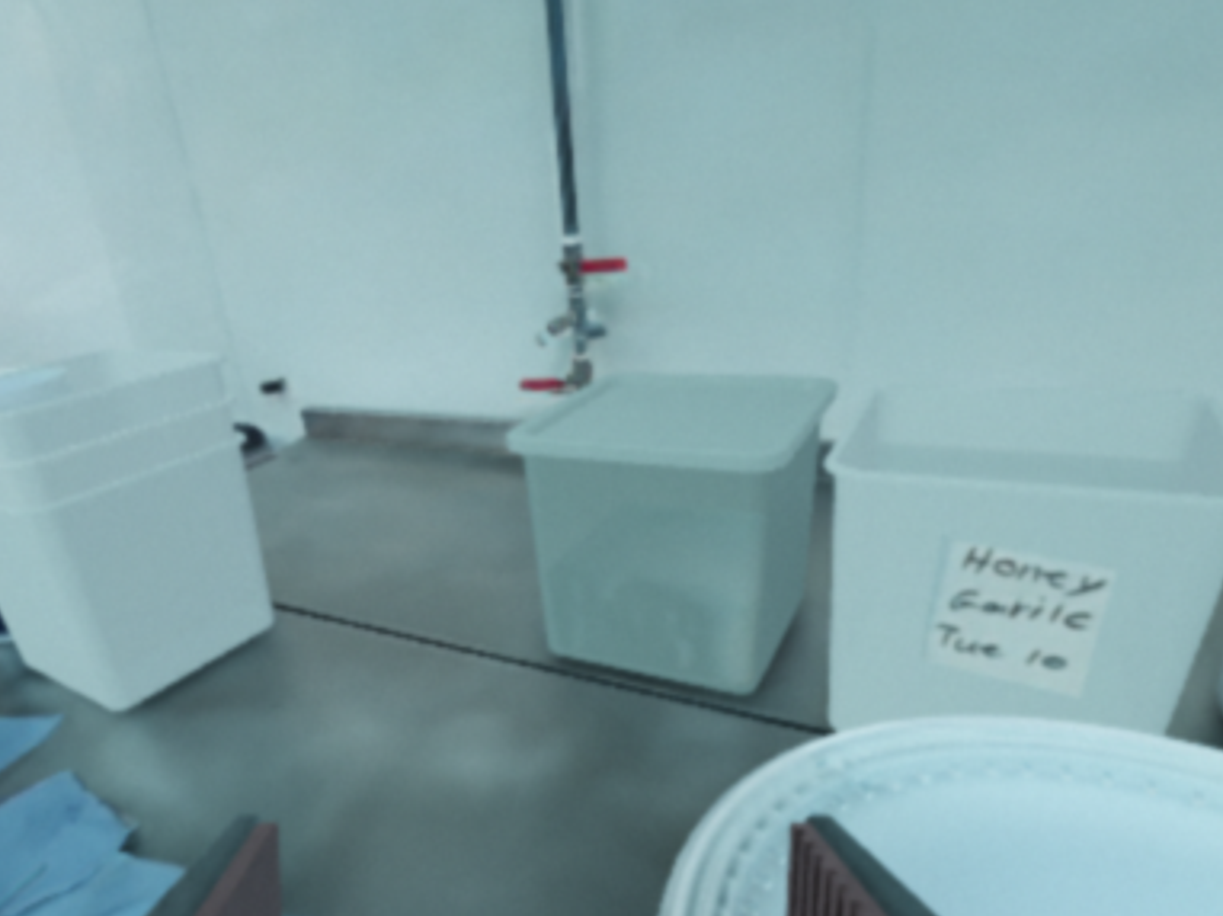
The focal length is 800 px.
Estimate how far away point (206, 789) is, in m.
0.679
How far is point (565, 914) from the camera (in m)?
0.526
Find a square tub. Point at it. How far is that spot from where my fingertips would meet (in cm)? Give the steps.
Where the fingertips would meet: pixel (530, 835), depth ≈ 14.4 cm
Square tub: pixel (673, 552), depth ≈ 68.1 cm
Ahead = object depth - fingertip depth = 68.1 - 14.4 = 53.7 cm
Right of the fingertips ≈ 13.9 cm
Down from the fingertips ≈ -6.0 cm
Straight-line distance = √(ahead² + right² + down²) = √(53.7² + 13.9² + (-6.0)²) = 55.8 cm
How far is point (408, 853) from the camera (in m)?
0.589
